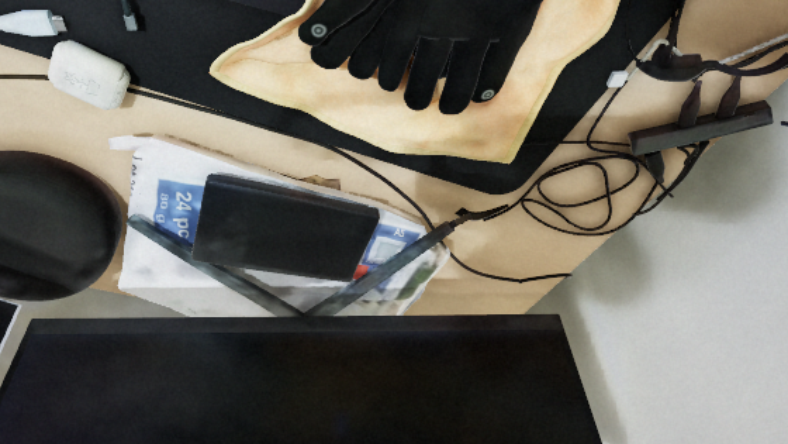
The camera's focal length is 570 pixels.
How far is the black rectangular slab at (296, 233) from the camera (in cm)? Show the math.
True span ≈ 16.7 cm
Opposite edges: (198, 216), (367, 246)
Apparent span = √((367 - 198)² + (246 - 216)²) = 172 px
Depth = focal length · true span / apparent span = 570 · 16.7 / 172 = 55.3 cm
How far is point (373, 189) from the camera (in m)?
0.588
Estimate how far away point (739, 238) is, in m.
0.654
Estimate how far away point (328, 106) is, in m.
0.498
